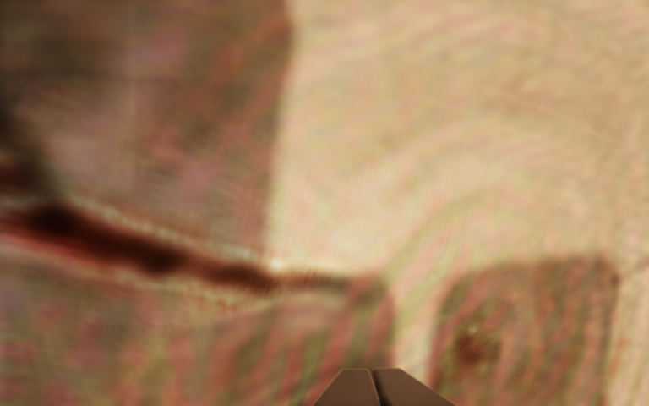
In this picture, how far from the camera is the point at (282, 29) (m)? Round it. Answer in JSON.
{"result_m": 0.10}

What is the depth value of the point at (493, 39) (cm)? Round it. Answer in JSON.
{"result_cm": 12}

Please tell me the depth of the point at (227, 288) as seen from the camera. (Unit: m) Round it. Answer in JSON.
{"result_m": 0.11}

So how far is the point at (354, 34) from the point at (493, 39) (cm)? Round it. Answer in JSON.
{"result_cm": 3}

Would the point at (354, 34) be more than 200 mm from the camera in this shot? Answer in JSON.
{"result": false}

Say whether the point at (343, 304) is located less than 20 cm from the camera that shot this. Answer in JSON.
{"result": true}

